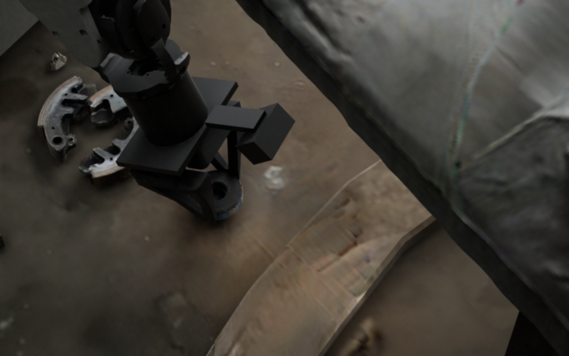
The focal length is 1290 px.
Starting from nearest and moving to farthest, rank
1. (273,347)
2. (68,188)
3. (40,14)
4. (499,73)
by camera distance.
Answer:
(499,73), (40,14), (273,347), (68,188)

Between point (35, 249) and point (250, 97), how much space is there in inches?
9.81

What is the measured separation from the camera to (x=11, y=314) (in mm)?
1090

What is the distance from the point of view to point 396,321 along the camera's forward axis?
3.571ft

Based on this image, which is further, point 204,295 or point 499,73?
point 204,295

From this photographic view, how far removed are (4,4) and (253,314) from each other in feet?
1.171

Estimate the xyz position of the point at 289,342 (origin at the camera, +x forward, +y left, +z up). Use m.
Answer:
(1.045, -0.004, -0.133)

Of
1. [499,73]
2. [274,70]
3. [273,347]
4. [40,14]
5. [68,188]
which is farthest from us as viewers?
[274,70]

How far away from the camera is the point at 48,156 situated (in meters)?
1.181

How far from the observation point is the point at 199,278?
111.1cm

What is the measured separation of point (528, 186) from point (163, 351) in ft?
1.761

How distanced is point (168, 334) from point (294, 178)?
189mm

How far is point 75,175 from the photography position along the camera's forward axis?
1170 millimetres

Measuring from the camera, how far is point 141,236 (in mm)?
1134

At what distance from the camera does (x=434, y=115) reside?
2.047 feet

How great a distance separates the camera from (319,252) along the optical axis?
3.587 ft

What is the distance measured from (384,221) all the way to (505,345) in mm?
146

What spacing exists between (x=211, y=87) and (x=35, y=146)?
0.662ft

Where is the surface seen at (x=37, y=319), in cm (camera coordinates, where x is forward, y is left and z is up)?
(108.8, 20.9, -11.9)

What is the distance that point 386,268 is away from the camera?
1.095m

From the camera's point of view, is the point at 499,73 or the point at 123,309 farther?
the point at 123,309

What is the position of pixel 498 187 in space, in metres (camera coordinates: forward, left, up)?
(0.601, -0.100, -0.005)

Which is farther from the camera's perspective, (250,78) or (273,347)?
(250,78)
